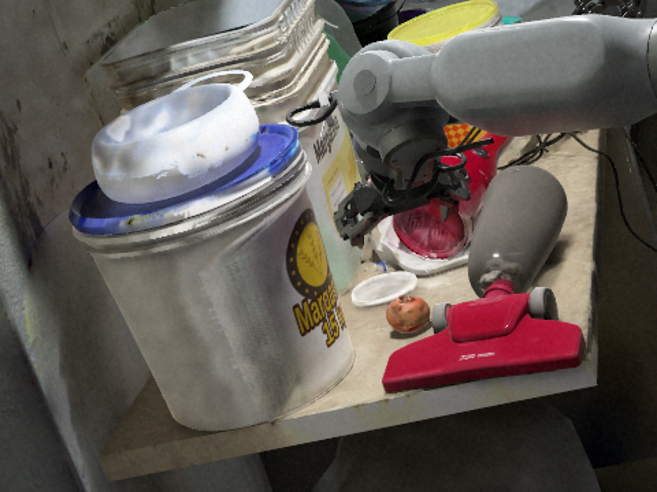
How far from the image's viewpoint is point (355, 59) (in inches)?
50.46

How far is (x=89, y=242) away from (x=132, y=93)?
312 millimetres

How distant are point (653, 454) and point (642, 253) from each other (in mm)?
442

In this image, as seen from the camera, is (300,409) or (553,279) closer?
(300,409)

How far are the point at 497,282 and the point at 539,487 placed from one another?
24.1cm

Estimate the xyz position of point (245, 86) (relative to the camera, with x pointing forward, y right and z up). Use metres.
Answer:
(1.821, -0.098, 0.189)

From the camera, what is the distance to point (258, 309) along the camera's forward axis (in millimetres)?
1688

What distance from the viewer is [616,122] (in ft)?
3.93

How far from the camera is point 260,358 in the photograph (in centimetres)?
170.5

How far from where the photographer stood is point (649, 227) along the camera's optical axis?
9.785 feet

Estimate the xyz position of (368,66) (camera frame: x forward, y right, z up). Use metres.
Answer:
(1.270, 0.033, 0.149)

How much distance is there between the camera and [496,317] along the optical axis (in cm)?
169.4

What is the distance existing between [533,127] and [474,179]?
0.81 meters

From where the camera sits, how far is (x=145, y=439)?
5.879ft

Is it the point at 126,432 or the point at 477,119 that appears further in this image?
the point at 126,432

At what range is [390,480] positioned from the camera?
5.965 ft

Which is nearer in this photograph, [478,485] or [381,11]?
[478,485]
